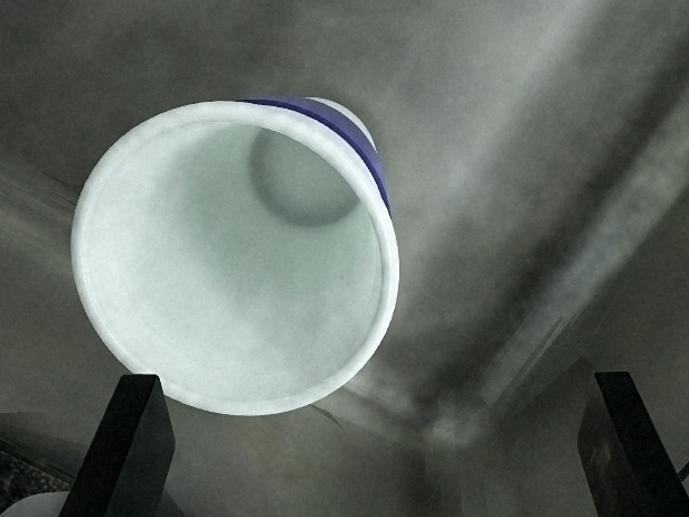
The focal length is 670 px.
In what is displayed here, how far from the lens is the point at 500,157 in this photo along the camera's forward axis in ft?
1.083

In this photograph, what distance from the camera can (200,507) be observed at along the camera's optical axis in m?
0.253

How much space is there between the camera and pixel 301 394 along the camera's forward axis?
0.651 ft

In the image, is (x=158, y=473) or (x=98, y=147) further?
(x=98, y=147)

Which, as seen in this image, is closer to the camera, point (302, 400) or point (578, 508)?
point (302, 400)

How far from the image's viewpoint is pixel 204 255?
0.261m

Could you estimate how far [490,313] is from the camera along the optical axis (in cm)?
35.3

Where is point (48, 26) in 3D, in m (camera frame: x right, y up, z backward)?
(-0.143, 0.112, -0.331)

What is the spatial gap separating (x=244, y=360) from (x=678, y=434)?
0.484 ft

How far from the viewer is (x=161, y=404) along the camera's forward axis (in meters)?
0.136

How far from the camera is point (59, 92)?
340 mm

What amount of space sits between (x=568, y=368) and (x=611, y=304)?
0.117ft

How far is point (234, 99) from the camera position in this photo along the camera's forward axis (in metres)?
0.335

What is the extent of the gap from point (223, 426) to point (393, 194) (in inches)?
5.49

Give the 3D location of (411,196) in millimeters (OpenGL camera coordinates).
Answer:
(34, 32, -342)

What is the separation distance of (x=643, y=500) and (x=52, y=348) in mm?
245

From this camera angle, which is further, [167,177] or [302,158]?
[302,158]
